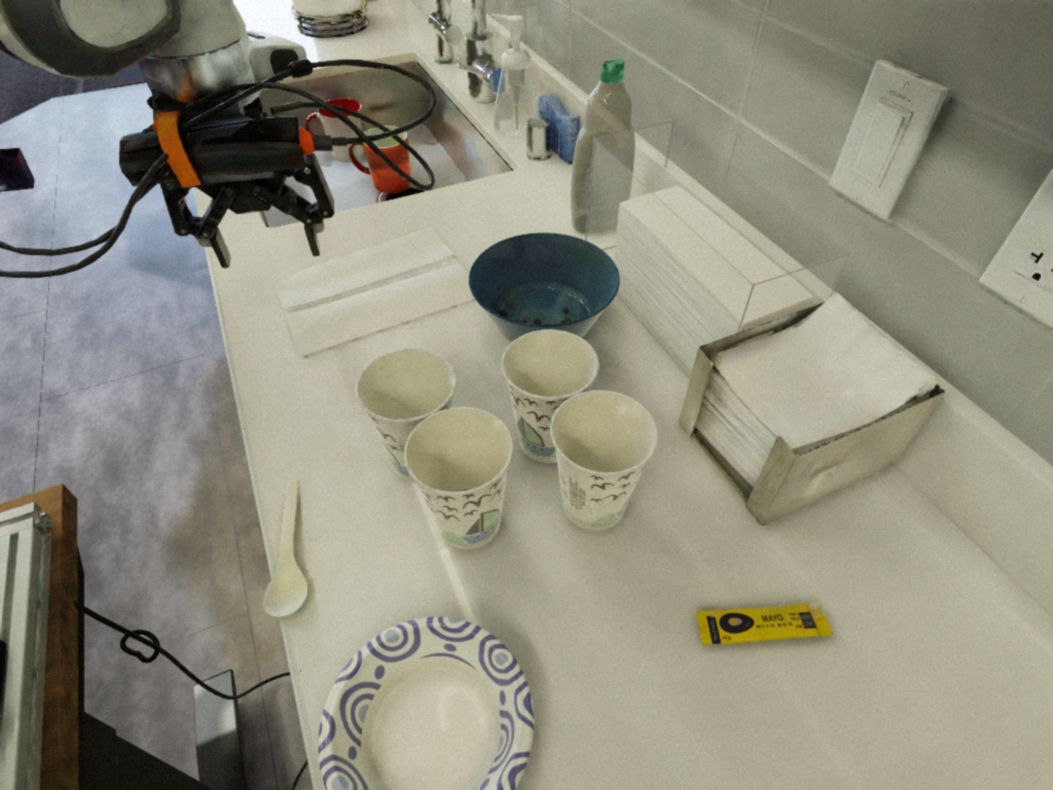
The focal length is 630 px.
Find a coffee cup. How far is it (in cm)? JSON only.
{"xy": [538, 365], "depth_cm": 63.0}
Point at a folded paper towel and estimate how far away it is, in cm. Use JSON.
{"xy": [398, 289], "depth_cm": 81.7}
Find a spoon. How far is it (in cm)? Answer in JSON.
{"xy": [285, 582], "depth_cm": 55.4}
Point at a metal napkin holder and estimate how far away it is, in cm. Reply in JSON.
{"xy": [865, 444], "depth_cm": 55.6}
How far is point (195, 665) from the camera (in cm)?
135.1
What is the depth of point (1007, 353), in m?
0.512
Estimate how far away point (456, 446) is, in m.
0.568
